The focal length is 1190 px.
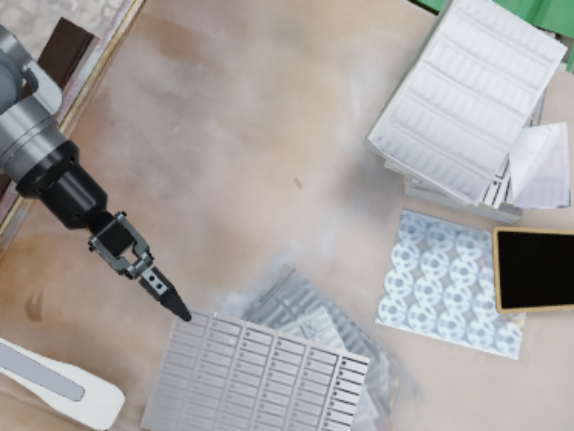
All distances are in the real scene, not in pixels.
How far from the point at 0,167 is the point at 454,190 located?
1.395ft

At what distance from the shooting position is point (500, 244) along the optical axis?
48.80 inches

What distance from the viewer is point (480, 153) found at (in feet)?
3.80

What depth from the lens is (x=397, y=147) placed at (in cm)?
115.1

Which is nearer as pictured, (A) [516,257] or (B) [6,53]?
(B) [6,53]

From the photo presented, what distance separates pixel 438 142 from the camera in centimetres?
115.5

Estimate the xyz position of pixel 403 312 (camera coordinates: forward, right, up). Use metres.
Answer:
(1.230, 0.121, -0.101)

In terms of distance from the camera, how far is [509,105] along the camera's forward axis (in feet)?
3.83

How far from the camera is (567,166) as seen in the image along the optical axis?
1.18 m

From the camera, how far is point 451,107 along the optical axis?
1.16 m

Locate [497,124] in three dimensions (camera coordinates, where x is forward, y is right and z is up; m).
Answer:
(1.163, 0.208, 0.090)

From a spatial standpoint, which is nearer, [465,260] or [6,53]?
[6,53]

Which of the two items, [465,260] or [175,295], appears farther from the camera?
[465,260]

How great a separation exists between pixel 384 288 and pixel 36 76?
1.340ft

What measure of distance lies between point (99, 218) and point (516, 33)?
1.476 feet

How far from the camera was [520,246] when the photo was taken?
1241mm

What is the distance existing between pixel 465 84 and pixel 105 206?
0.37m
